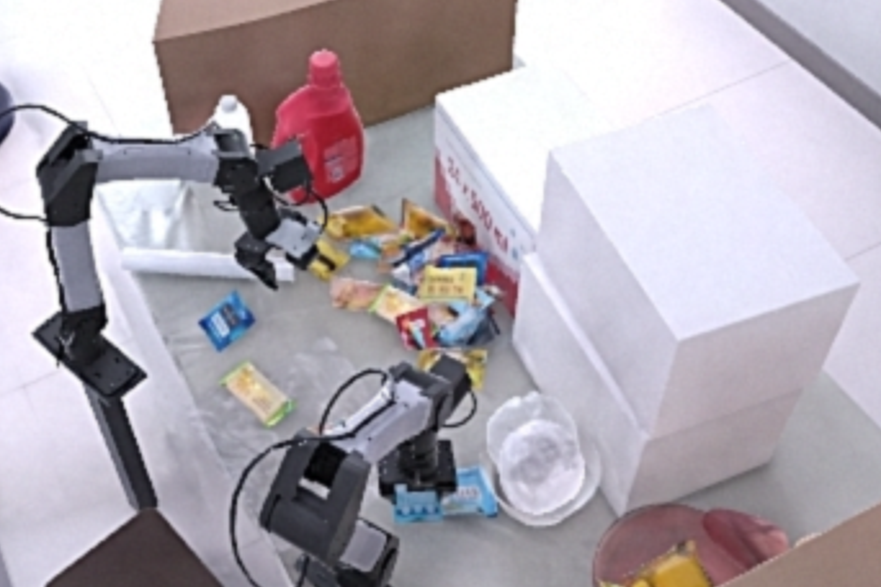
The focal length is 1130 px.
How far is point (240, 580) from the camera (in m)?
2.163
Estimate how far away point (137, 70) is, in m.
3.193
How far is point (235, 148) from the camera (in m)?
1.641
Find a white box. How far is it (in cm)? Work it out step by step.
Position in the image: (653, 220)
Opposite edges: (614, 129), (777, 396)
Size in the image = √((777 - 614)² + (396 - 129)²) = 313 px
True size ≈ 41.0 cm
Distance from the camera = focal length × true size / size in the image = 1130 × 41.0 / 313 = 148.0 cm
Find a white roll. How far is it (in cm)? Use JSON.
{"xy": [212, 261], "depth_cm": 196.1}
